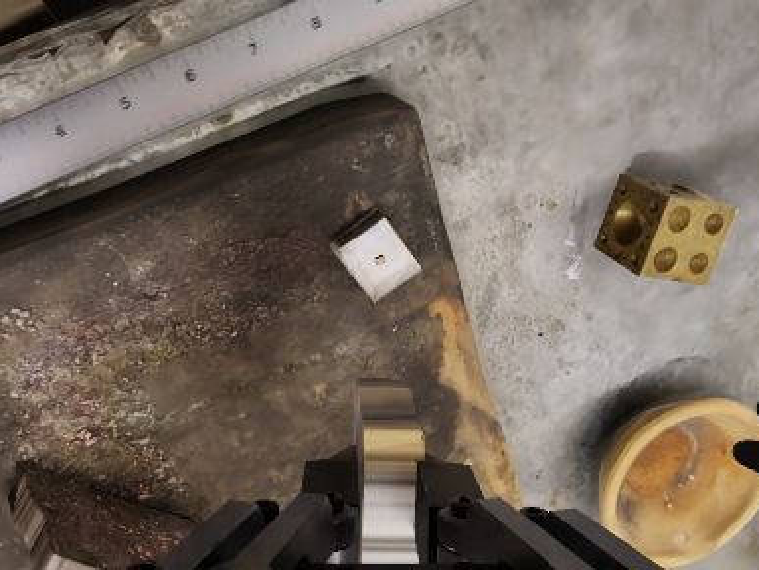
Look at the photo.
how do i move the hand so it points straight at the small white box seen at (x=360, y=238), left/right and up/down
A: left: 0.4 cm / up: 5.3 cm B: left: 0.4 cm / down: 5.3 cm
Answer: A
how do i move the hand so it points straight at the steel ruler seen at (x=214, y=82), left/right and up/down
A: left: 5.8 cm / up: 11.1 cm B: right: 5.8 cm / down: 11.1 cm C: left: 5.8 cm / down: 11.1 cm D: right: 5.8 cm / up: 11.1 cm
Answer: A
how do i move the hand so it points straight at the brass dapping block seen at (x=643, y=236), left/right and up/down
A: left: 11.6 cm / down: 5.1 cm B: right: 11.6 cm / up: 5.1 cm C: right: 11.6 cm / down: 5.1 cm D: left: 11.6 cm / up: 5.1 cm
Answer: B
Suppose you drive the end effector forward by 20 cm. Would you still come up short of the steel ruler seen at (x=214, y=82)?
A: No B: Yes
Answer: A
What forward distance along the approach axis separates the fingertips from the brass dapping block seen at (x=643, y=236)?
A: 13.6 cm B: 28.9 cm
Answer: A
